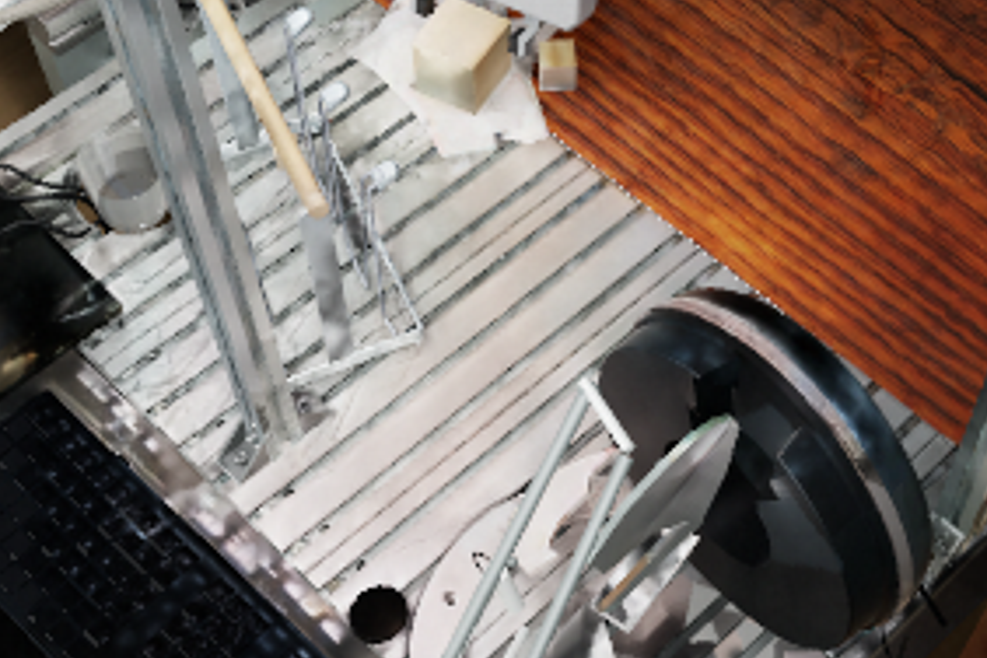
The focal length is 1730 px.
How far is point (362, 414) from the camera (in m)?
1.291
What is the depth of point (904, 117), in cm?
145.0
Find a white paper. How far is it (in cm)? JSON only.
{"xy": [519, 96], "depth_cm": 144.7}
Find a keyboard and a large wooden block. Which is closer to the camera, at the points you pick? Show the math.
Keyboard: pixel (187, 656), depth: about 118.7 cm
Large wooden block: pixel (453, 75), depth: about 140.8 cm
Depths: 118.7 < 140.8
Closer: keyboard
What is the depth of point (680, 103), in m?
1.453
